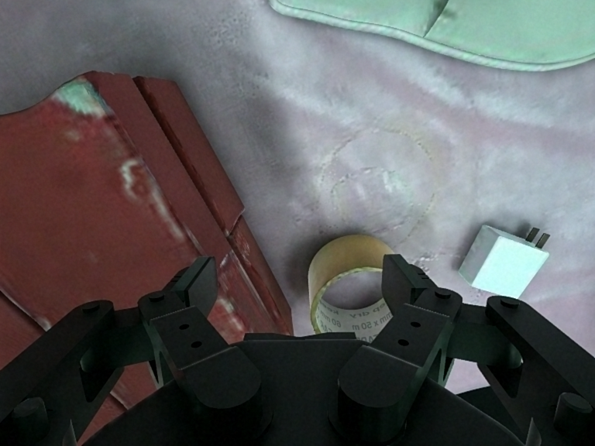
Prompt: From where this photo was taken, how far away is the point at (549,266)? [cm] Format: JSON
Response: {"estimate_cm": 30.3}

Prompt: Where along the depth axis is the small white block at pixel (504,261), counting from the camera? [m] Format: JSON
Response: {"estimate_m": 0.270}

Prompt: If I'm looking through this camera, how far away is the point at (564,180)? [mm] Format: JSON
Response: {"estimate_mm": 271}

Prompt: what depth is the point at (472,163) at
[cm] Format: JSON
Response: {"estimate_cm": 26.6}

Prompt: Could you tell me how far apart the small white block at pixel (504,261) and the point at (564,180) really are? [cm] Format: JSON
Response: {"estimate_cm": 8.7}

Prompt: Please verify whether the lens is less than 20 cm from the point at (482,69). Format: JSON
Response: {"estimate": false}

